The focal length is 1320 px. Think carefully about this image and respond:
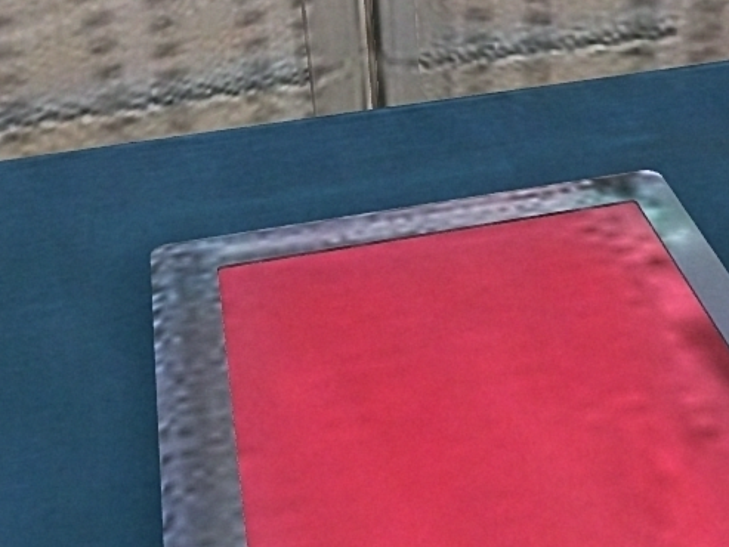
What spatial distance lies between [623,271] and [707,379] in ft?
0.095

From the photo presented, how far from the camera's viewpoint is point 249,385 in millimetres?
197

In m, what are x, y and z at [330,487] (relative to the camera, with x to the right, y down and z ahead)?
(-0.005, 0.029, 0.178)

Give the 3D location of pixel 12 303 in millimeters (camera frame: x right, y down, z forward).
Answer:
(-64, 6, 239)

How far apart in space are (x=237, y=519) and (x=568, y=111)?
142mm

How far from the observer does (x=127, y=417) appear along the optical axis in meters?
0.211

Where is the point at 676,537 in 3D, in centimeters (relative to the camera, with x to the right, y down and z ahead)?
(3.9, 3.3, 16.6)

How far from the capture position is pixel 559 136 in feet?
0.900

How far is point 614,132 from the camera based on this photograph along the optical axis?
0.899ft

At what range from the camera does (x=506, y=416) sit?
0.187m

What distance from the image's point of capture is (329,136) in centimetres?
28.2

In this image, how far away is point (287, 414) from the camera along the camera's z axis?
7.52 inches

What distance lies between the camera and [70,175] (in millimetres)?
277

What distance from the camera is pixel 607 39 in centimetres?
51.7
